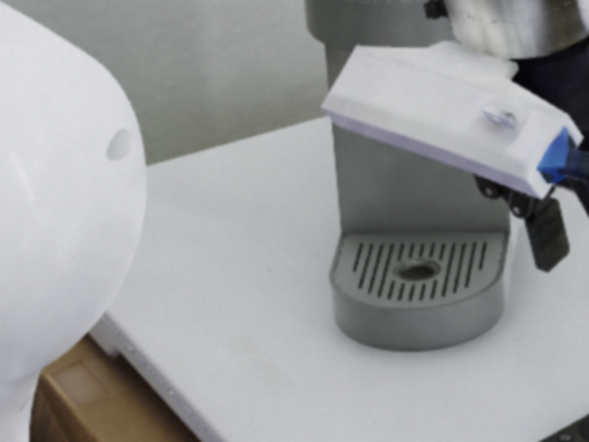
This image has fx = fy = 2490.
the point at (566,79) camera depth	1.19 metres
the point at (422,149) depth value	1.18 metres
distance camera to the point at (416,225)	1.56 metres
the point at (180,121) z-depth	1.98 metres
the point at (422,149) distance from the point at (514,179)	0.06 metres
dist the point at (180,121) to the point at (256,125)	0.07 metres
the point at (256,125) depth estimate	2.02 metres
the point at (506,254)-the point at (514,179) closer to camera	The point at (514,179)
